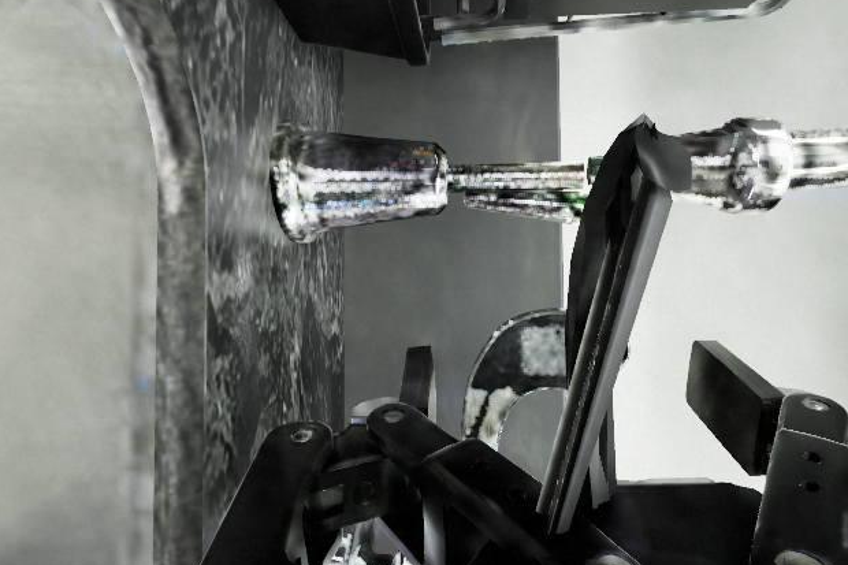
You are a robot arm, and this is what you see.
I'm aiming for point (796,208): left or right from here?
Looks like right.
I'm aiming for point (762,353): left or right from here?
Looks like right.
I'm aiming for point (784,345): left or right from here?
Looks like right.
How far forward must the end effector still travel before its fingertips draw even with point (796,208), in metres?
I'd say 0.089m.
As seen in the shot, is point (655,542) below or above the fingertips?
In the shot, point (655,542) is below the fingertips.
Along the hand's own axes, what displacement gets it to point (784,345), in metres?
Move 0.126m right, 0.026m down and 0.067m forward.
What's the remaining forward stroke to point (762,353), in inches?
Roughly 2.6in.
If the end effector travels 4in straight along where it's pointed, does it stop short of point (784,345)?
no
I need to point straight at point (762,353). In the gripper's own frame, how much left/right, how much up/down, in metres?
Move the gripper 0.116m right and 0.030m down.
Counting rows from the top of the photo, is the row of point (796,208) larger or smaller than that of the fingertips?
The row number is smaller for point (796,208).
